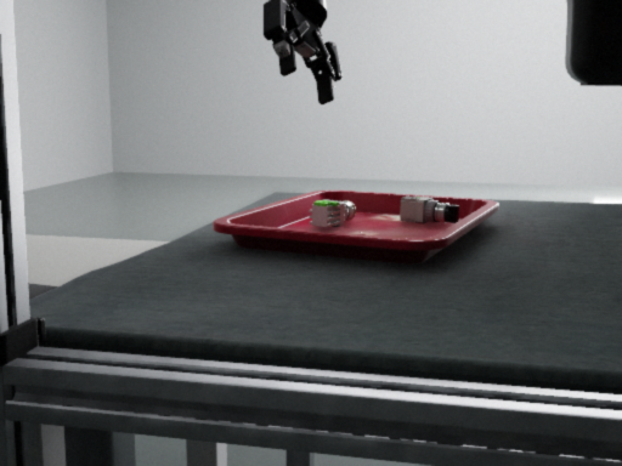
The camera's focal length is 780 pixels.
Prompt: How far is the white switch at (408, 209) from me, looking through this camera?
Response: About 0.974 metres.

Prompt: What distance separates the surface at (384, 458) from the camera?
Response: About 0.465 metres.

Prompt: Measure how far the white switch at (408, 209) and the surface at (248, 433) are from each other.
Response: About 0.540 metres.

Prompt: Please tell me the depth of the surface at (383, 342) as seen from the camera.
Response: About 0.527 metres.

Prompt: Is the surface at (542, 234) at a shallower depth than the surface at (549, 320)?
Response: No.

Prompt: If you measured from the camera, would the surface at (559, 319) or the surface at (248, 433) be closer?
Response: The surface at (248, 433).

